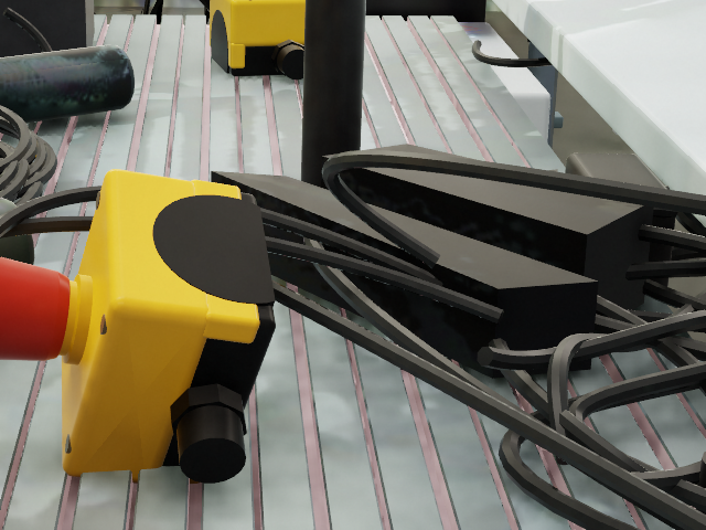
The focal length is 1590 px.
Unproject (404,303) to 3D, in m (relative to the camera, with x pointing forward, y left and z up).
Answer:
(0.628, -0.020, -0.015)

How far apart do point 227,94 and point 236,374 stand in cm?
54.6

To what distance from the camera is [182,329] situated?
0.491m

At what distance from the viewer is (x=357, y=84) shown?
708mm

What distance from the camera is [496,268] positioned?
60.5 cm

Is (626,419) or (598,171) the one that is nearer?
(626,419)

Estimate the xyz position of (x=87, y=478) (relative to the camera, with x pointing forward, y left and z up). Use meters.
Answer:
(0.522, 0.087, -0.070)

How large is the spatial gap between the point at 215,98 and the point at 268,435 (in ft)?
1.632

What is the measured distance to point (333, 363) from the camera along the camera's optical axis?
24.25 inches

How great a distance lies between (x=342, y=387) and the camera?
59.5 cm

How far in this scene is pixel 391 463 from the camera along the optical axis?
0.536 meters

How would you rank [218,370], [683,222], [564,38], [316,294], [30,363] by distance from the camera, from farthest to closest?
[564,38]
[683,222]
[316,294]
[30,363]
[218,370]

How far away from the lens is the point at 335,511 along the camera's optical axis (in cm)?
50.4

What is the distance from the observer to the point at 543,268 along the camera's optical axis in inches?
23.89

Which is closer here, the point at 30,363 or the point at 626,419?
the point at 626,419

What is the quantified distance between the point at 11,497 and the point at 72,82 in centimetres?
46.3

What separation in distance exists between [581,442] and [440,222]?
17.7 cm

